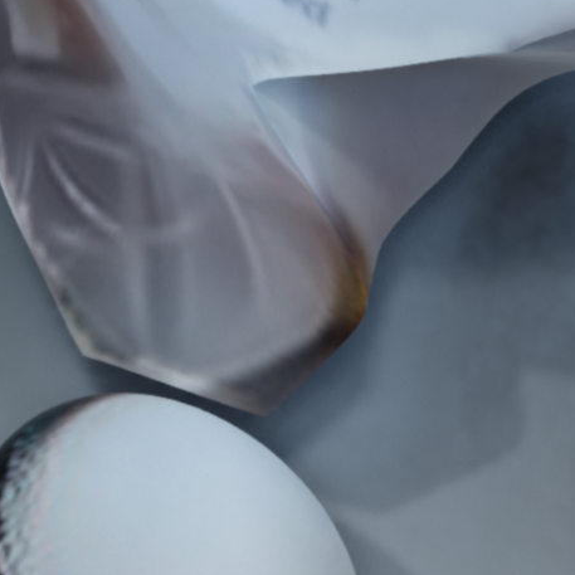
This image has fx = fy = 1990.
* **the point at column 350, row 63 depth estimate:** 219 mm.
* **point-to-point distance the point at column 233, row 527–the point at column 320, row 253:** 38 mm.
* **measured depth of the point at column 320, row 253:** 242 mm.
